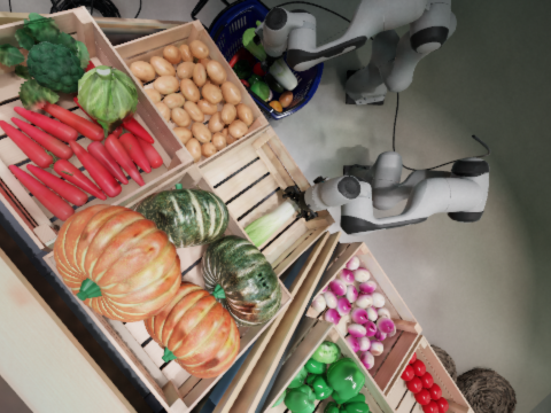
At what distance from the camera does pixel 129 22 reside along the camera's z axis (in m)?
0.856

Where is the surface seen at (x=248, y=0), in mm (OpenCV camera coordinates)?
(-113, -826, 1166)

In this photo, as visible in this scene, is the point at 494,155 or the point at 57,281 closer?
the point at 57,281

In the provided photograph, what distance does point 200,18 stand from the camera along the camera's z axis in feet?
4.821

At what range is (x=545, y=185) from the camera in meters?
1.820

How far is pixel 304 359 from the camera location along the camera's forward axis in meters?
0.737

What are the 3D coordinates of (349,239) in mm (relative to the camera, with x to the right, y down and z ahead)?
(408, 184, 1679)

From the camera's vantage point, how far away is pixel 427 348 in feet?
4.034

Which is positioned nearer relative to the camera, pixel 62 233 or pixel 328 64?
pixel 62 233

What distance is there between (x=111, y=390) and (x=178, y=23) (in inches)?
44.01

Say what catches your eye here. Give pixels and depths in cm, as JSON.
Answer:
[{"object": "orange pumpkin", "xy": [100, 264], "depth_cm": 42.8}, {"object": "carrot", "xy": [80, 123], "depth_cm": 68.0}, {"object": "wooden crate", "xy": [398, 356], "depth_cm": 115.9}, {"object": "green pepper", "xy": [342, 374], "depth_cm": 77.3}]

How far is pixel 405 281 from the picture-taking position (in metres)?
1.748

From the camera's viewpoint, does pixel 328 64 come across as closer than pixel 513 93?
Yes

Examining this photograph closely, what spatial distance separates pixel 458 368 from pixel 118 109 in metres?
2.233

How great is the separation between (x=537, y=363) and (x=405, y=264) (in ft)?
3.539

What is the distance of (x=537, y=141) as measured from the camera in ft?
5.869

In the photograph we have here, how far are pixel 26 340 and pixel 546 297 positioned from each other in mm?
2511

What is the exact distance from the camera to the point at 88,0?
1361mm
